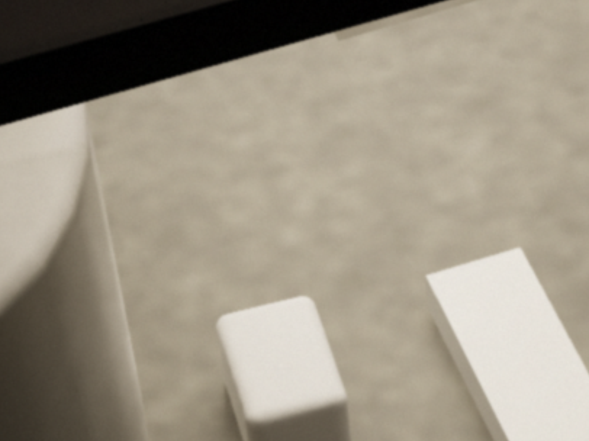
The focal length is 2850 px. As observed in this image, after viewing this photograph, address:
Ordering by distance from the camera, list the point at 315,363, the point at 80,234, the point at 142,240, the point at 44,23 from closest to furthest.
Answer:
the point at 44,23, the point at 80,234, the point at 315,363, the point at 142,240

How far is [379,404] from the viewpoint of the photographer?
1716mm

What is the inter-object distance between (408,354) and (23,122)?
36.1 centimetres

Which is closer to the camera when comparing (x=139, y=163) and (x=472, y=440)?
(x=472, y=440)

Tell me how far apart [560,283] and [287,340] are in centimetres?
19.6

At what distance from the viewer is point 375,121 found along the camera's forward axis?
1.89 metres

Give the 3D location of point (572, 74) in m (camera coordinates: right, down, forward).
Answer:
(0.186, -0.097, 1.900)

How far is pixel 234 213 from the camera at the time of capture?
1836mm

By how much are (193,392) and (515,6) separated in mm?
395

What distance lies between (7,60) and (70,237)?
766 mm

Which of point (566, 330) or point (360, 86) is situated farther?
point (360, 86)

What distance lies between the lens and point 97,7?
699 mm

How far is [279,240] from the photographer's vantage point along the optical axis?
1817 mm

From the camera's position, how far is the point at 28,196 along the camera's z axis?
4.753 ft

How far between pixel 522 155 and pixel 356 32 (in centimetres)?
16.6

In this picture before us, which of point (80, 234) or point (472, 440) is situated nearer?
point (80, 234)

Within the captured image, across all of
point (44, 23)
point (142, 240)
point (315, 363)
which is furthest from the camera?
point (142, 240)

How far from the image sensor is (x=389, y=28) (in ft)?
6.39

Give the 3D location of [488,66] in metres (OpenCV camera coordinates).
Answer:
(0.130, -0.104, 1.913)

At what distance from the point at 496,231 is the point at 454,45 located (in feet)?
0.58

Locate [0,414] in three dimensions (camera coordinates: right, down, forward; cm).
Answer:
(-15.0, 9.9, 145.4)

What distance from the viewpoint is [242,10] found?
708mm

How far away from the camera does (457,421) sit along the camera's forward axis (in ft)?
5.58
